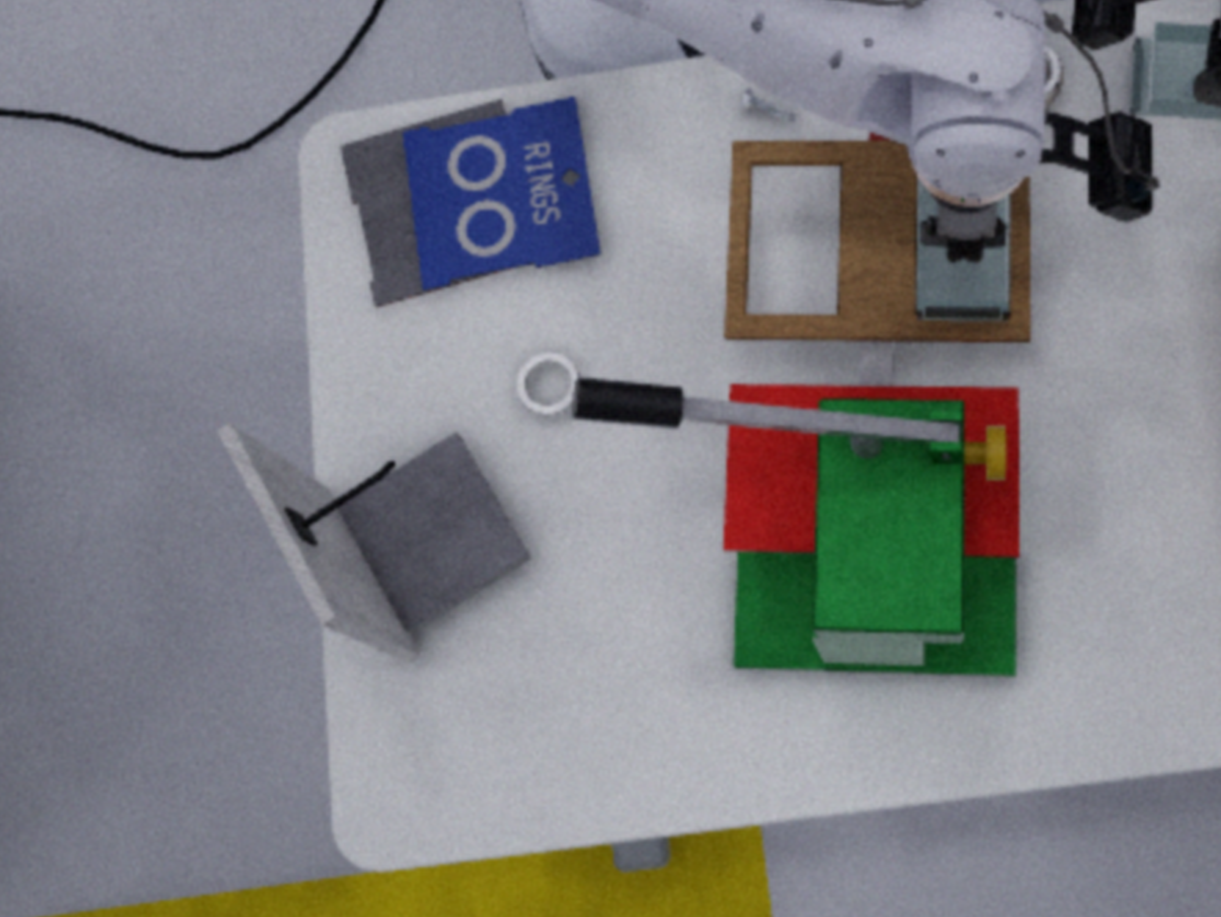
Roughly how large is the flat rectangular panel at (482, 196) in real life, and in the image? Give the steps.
Physical span ≈ 14.2 cm
Edge pixels: (412, 211), (588, 175)
Apparent span = √((588 - 412)² + (211 - 175)²) = 180 px
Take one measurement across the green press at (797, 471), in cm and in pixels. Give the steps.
Physical span ≈ 38.5 cm
Edge pixels: (791, 671), (807, 141)
Apparent span = √((807 - 791)² + (671 - 141)²) = 530 px
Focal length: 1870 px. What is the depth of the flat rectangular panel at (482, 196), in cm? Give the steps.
Distance from the camera = focal length · physical span / apparent span = 1870 · 14.2 / 180 = 147.5 cm
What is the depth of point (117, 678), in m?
2.109
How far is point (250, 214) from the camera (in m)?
2.265
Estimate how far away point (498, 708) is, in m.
1.361
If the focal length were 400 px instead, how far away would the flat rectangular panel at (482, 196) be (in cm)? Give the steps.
Distance from the camera = focal length · physical span / apparent span = 400 · 14.2 / 180 = 31.6 cm
